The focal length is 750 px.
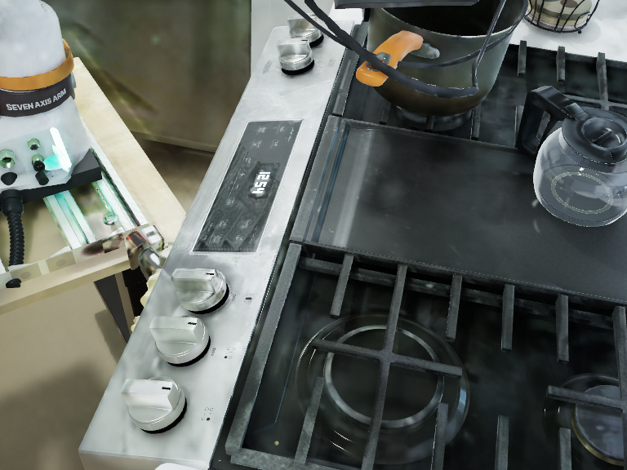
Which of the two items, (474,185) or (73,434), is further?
(73,434)

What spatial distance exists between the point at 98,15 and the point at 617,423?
164.6 cm

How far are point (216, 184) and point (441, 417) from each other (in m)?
0.425

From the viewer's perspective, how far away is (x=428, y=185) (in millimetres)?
915

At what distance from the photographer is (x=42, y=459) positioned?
64.31 inches

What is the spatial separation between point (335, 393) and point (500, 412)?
0.169 meters

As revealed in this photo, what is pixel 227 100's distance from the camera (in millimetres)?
2042

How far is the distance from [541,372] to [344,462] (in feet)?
0.776

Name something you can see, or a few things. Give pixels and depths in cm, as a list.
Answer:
- glass coffee carafe (571,150): 83.1 cm
- griddle plate (489,199): 90.4 cm
- range knob (179,339): 75.3 cm

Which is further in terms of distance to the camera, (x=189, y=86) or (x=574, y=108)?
(x=189, y=86)

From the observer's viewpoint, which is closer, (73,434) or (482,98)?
(482,98)

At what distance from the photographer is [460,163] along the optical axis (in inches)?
37.23

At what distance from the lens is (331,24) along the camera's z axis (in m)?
0.701

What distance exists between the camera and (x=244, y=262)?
0.847m

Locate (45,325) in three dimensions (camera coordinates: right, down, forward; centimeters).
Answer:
(-66.3, 22.3, 187.0)

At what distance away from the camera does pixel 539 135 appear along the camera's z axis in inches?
41.98

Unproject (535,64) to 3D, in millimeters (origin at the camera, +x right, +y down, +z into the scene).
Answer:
(341, -262, 1150)

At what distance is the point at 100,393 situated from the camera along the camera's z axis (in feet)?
5.740
